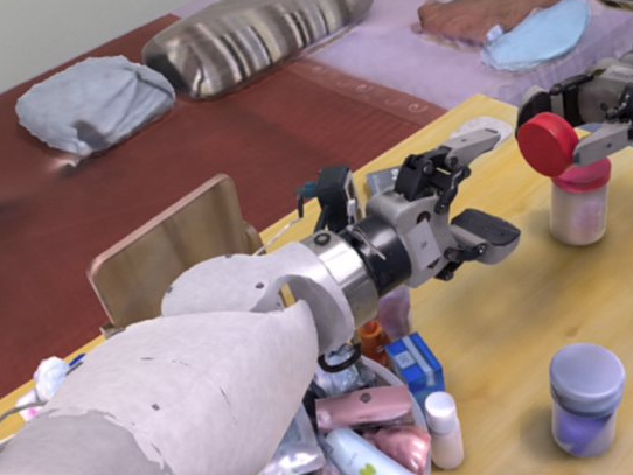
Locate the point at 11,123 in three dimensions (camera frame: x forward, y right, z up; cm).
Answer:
(198.0, -90.5, 33.9)

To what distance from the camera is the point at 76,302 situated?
1.282 meters

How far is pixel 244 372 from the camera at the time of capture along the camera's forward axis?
1.083ft

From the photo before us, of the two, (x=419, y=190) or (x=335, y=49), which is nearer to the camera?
(x=419, y=190)

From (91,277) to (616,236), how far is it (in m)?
0.600

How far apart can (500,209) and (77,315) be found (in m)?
0.798

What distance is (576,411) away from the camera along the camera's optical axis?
56.9 cm

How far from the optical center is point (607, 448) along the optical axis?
0.612 m

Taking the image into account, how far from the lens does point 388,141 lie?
58.50 inches

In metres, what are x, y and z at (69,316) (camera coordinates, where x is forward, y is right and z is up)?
(1.255, -0.463, -0.149)

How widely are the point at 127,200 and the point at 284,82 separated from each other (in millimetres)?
553

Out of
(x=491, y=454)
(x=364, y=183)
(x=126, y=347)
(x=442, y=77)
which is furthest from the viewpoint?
(x=442, y=77)

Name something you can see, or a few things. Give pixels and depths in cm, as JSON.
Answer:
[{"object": "pink snap case", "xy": [359, 409], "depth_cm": 58.7}, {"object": "cylindrical container", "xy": [588, 440], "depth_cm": 59.5}, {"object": "pale squeeze tube", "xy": [350, 451], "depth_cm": 57.1}, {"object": "grey pillow", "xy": [84, 126], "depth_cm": 165.6}]

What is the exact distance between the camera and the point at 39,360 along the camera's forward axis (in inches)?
46.60

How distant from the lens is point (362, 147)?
4.884 ft

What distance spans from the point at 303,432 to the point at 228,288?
0.213 metres

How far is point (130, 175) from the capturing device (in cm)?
160.3

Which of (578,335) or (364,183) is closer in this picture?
(578,335)
